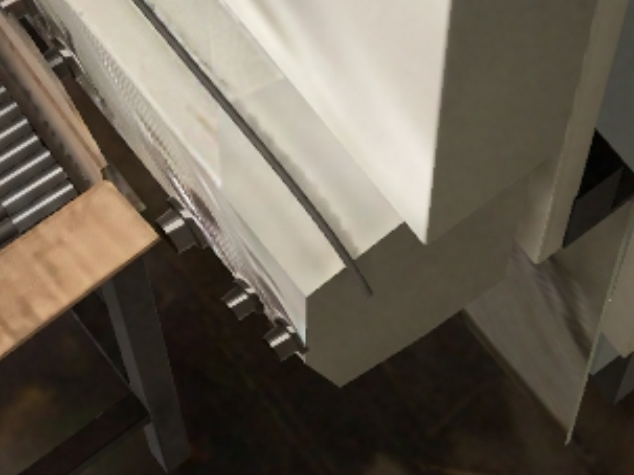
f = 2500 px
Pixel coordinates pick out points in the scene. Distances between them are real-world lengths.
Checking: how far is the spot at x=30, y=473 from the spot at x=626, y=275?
0.75 meters
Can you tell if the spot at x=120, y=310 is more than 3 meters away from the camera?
no
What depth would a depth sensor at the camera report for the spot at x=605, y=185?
1.53 meters
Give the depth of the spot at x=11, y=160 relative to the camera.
1.58 meters
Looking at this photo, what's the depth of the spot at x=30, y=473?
2.10 meters
